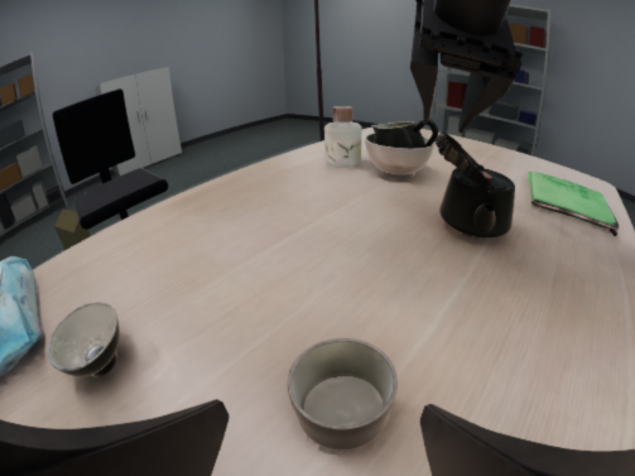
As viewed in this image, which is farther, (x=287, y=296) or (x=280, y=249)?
(x=280, y=249)

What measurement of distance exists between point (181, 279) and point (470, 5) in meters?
0.346

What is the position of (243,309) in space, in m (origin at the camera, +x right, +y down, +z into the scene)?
(-0.064, 0.061, 0.248)

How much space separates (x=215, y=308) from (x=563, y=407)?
0.288 metres

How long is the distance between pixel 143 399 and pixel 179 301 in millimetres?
105

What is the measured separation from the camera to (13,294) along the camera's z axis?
0.191 m

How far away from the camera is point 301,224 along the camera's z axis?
1.199 ft

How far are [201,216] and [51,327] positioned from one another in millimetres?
248

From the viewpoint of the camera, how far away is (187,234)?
1.190 feet

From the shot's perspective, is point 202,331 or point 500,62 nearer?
point 500,62

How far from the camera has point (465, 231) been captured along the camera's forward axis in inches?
12.14

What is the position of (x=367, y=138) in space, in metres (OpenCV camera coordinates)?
(0.085, -0.172, 0.493)

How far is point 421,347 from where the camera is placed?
202 millimetres

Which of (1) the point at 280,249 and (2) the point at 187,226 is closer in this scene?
(1) the point at 280,249

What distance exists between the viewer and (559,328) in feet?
0.629

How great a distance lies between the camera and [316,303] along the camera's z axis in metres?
0.250

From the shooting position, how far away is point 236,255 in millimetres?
317

